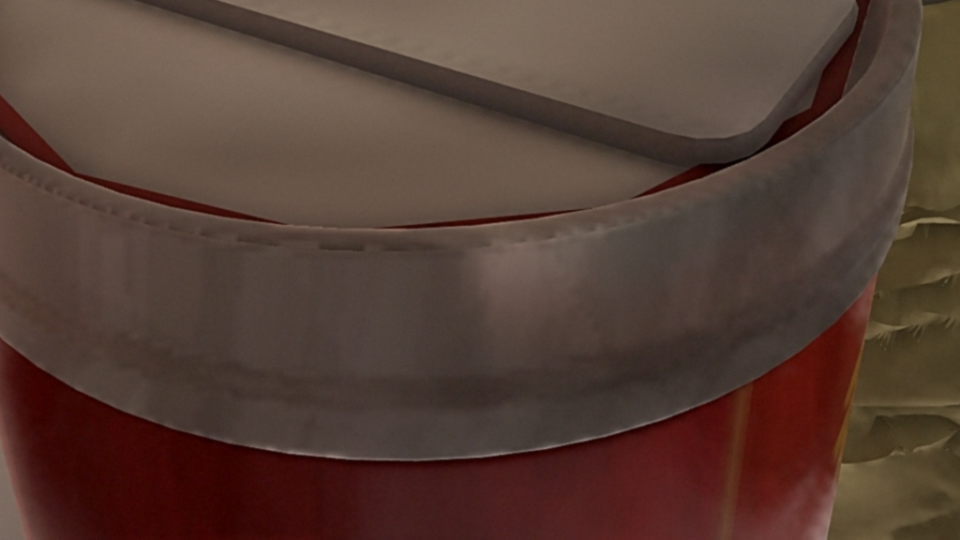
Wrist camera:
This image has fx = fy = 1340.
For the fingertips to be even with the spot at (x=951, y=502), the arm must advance 1.6 inches.
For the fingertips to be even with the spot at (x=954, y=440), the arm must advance 1.5 inches.
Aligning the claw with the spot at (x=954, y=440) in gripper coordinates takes 2.5 inches right and 1.1 inches down.
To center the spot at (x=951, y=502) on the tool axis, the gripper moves 2.6 inches right and 1.5 inches down.
